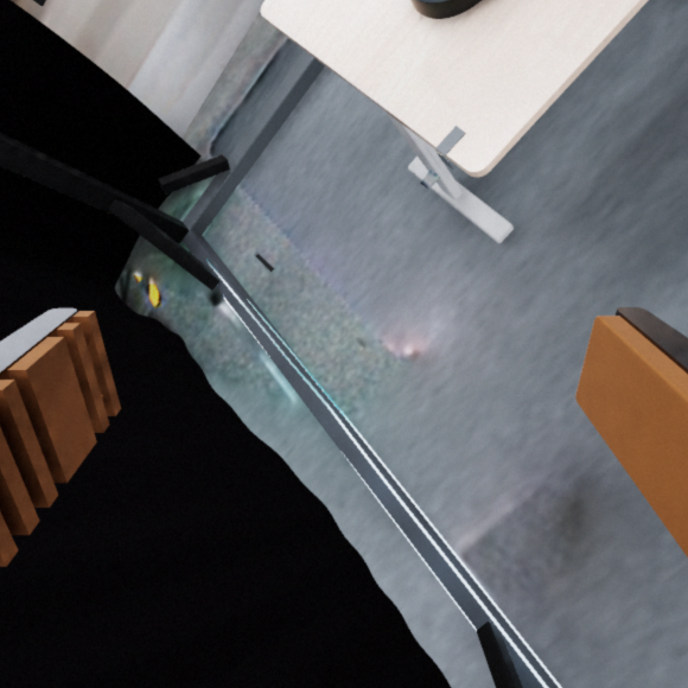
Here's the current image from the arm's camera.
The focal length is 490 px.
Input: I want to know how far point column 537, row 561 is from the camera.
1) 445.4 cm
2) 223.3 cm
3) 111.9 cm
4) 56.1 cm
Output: 3
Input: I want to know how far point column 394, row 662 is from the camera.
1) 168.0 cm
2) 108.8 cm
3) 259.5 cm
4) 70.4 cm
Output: 2
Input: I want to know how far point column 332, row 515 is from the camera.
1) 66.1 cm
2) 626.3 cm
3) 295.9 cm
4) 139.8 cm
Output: 4
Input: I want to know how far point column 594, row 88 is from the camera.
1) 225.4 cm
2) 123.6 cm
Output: 2
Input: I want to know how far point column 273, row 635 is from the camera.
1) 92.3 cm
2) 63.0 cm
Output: 1
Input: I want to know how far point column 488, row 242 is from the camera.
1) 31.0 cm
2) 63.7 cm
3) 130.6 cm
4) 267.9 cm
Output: 3
